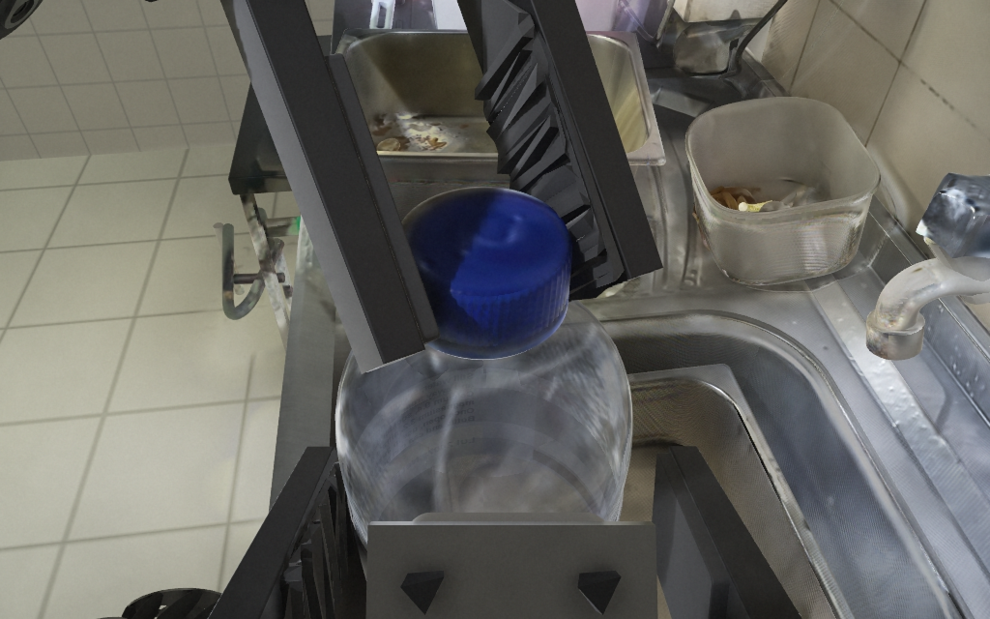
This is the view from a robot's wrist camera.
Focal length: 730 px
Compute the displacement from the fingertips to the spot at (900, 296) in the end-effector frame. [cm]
right 15.3; up 1.6; forward 11.6
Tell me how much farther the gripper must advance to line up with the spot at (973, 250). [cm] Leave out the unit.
9.8
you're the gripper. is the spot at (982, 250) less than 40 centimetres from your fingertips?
Yes
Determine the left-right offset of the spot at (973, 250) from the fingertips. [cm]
right 16.5
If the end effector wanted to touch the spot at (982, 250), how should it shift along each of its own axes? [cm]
right 16.8; up 3.8; forward 9.8
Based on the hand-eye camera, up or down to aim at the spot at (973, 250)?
up
